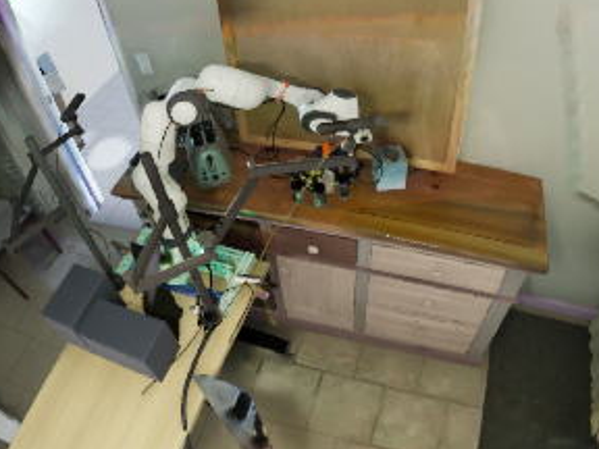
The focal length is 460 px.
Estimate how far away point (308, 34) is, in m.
1.462
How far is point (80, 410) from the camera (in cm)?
144.8
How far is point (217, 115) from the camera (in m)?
2.013
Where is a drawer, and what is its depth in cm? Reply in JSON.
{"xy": [464, 306], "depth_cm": 180.6}
